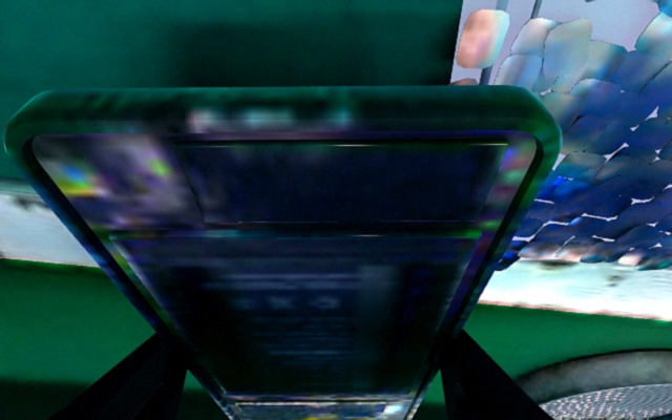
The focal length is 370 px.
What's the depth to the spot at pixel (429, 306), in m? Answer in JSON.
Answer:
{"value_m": 0.077}
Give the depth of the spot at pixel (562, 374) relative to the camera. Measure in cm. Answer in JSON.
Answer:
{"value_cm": 19.7}
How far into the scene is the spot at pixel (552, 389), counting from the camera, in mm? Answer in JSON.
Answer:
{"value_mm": 197}
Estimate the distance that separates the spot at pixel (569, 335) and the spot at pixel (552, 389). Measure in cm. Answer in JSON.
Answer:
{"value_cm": 4.1}
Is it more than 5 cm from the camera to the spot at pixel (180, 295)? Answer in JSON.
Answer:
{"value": true}
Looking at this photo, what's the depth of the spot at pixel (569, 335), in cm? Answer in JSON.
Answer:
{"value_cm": 17.8}
